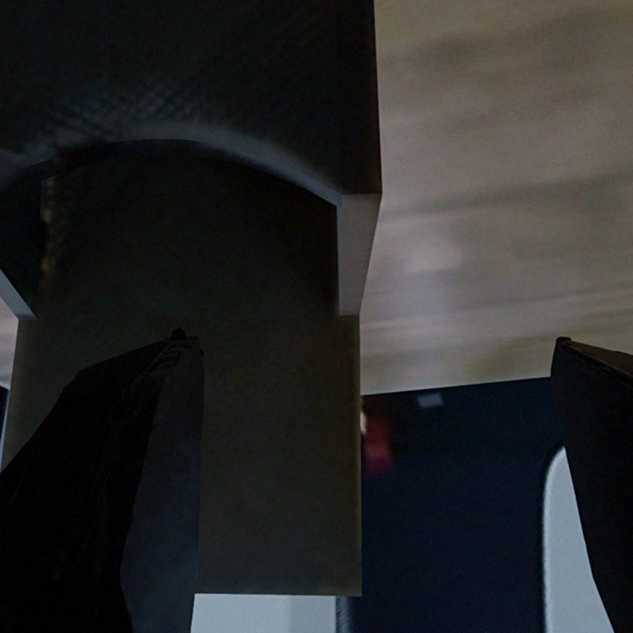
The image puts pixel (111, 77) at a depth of 14.0 centimeters.
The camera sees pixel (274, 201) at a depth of 18.0 centimeters.
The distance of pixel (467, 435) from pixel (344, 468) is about 118.6 centimeters.
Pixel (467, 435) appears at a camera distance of 131.0 centimeters.
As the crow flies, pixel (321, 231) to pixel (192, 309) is 3.5 centimeters.
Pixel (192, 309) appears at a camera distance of 17.5 centimeters.
